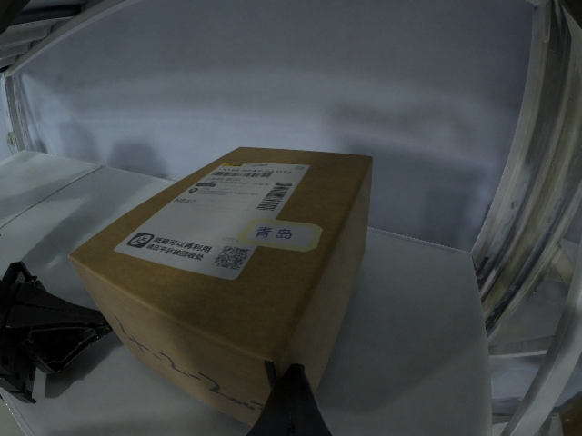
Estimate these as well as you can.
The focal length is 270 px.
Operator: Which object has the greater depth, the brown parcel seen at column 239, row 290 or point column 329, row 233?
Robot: point column 329, row 233
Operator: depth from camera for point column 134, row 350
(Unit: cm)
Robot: ~15.0 cm
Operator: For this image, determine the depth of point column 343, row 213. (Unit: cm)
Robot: ~13.8 cm
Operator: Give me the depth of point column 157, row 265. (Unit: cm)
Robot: ~10.8 cm
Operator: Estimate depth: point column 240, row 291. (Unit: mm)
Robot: ~94 mm
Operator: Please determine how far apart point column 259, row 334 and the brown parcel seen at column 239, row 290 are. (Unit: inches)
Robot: ~0.9 in
